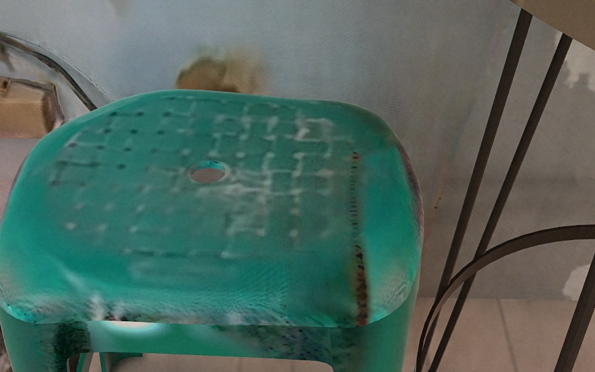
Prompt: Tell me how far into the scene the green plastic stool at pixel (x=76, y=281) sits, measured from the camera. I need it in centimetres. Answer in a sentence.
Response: It's 53.2 cm away.

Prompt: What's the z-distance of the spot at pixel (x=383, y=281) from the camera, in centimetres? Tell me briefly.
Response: 53.9 cm, roughly.

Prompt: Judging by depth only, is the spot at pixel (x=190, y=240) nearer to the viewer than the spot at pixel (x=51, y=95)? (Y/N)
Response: Y

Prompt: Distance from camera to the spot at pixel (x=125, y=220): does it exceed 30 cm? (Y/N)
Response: Y

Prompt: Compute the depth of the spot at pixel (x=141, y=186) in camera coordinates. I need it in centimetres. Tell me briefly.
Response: 60.0 cm from the camera.

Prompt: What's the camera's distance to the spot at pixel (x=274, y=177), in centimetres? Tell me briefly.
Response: Around 60.8 cm.

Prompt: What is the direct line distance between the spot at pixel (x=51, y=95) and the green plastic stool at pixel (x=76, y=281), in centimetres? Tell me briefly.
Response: Around 40.6 cm, point to point.

